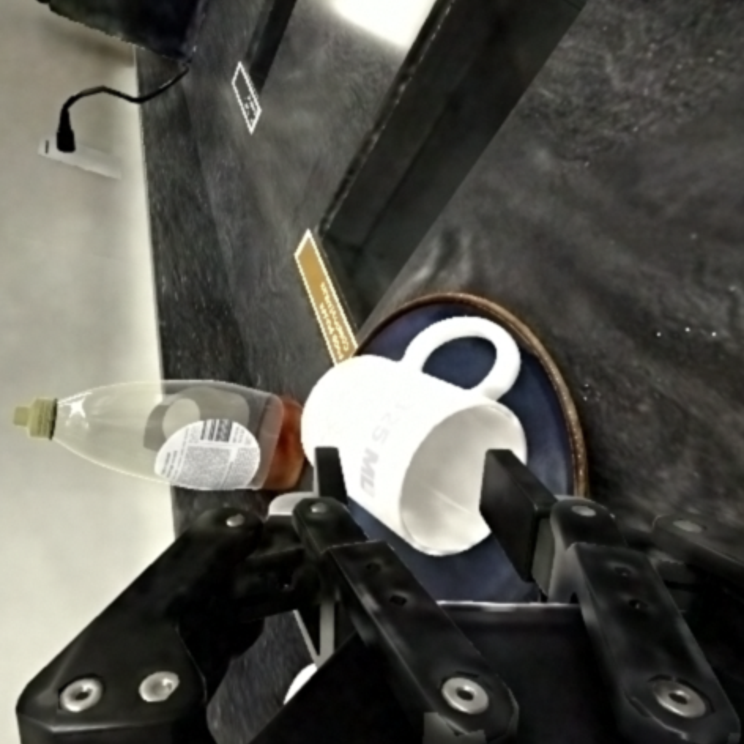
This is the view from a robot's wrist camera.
The sideways correction needed to align the end effector with the white mug at (x=443, y=429) is 5.2 centimetres to the right.
The approach depth from the fingertips to the clear soap bottle at (x=232, y=445) is about 26.5 centimetres.
Only counting the approach direction, the white mug at (x=443, y=429) is forward of the fingertip plane by 15.4 centimetres.
